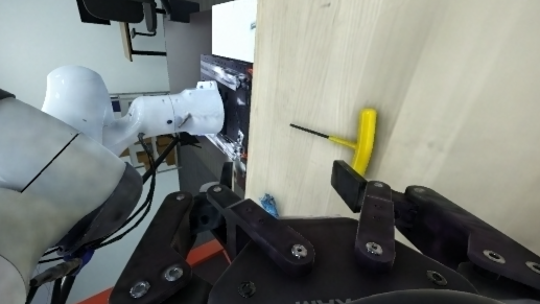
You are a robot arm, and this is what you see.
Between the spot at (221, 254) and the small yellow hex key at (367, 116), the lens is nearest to the small yellow hex key at (367, 116).
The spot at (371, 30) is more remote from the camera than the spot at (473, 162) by 31 millimetres.
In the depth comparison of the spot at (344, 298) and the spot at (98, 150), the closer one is the spot at (344, 298).
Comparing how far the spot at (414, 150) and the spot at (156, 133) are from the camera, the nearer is the spot at (414, 150).
